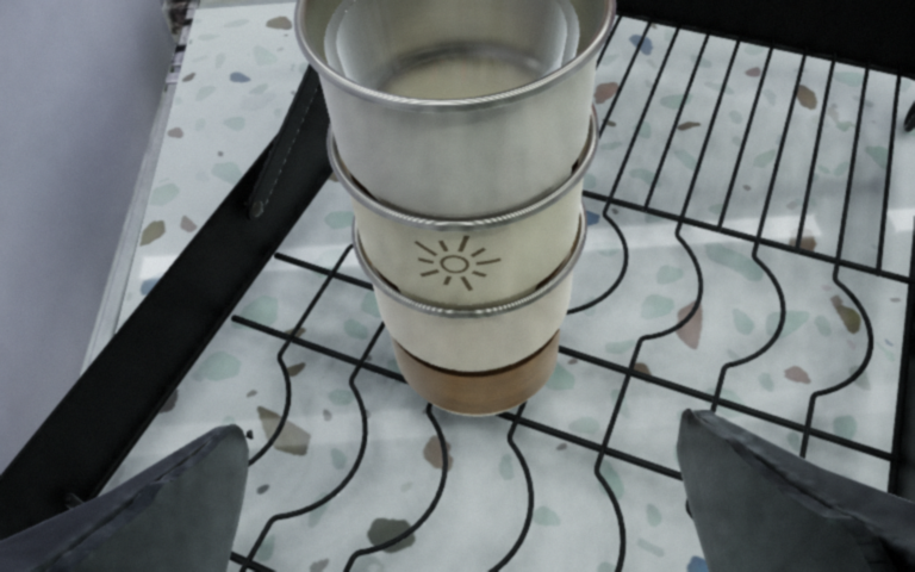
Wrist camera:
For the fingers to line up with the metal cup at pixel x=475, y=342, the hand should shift 0.3 inches to the right.
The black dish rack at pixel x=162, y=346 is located 7.5 inches from the end effector's fingertips.
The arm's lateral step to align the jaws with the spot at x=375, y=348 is 1.4 inches to the left.
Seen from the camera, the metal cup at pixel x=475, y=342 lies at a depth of 9.5 inches.
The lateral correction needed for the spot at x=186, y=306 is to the left.
